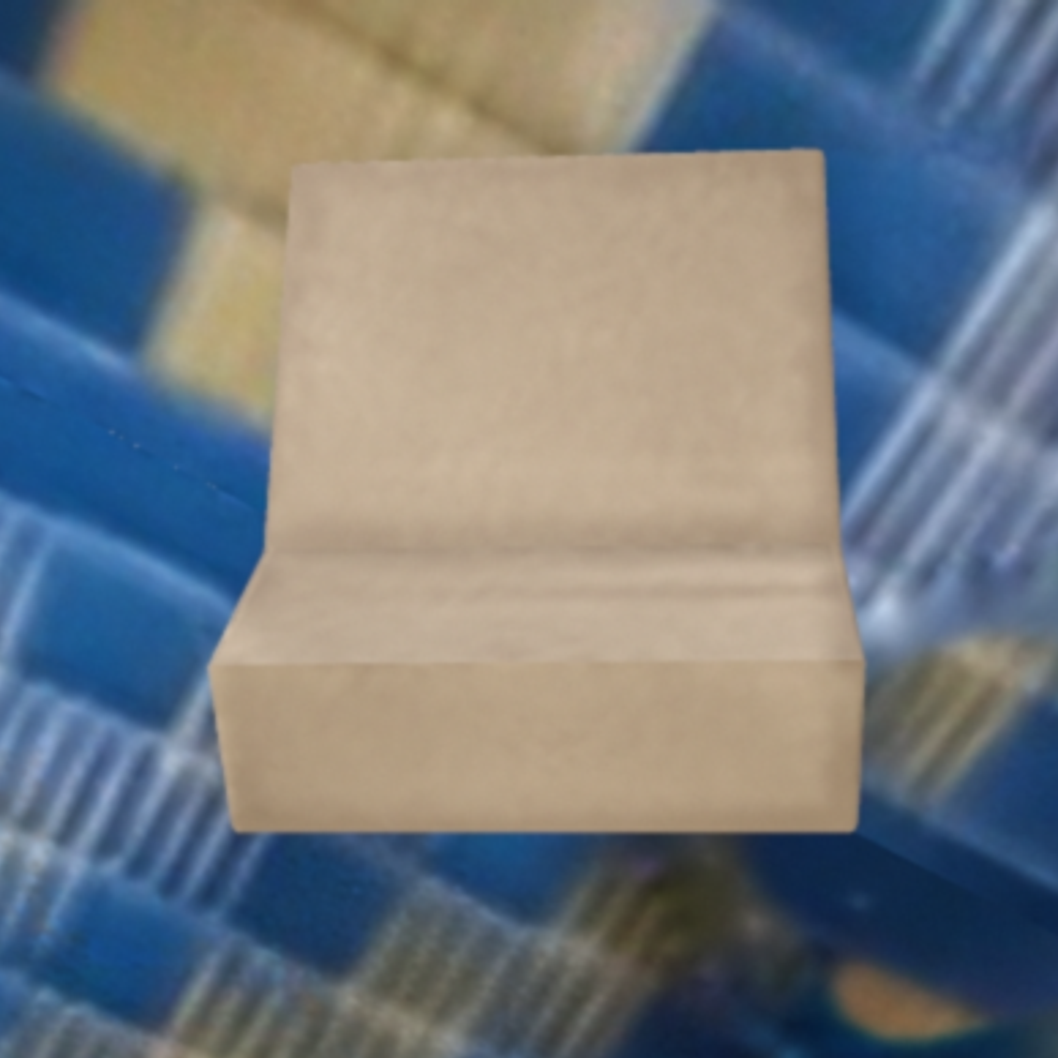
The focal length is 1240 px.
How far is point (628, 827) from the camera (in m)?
0.093
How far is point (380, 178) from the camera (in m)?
0.111
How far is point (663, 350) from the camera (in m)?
0.106
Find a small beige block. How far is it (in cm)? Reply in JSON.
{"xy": [486, 631], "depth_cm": 9.2}
